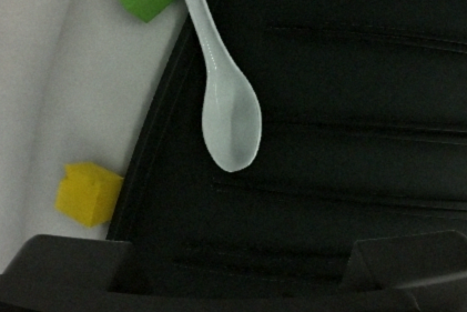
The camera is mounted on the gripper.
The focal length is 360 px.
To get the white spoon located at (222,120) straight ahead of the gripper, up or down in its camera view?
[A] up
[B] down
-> [A]
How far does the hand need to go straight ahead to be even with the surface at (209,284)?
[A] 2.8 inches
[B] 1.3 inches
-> [A]
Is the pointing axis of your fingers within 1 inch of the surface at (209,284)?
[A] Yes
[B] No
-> [B]
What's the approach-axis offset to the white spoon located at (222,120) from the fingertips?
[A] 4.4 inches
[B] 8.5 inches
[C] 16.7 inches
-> [A]
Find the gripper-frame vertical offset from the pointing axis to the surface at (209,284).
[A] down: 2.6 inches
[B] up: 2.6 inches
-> [A]
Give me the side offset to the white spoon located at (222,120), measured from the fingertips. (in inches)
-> Left: 0.7 inches.
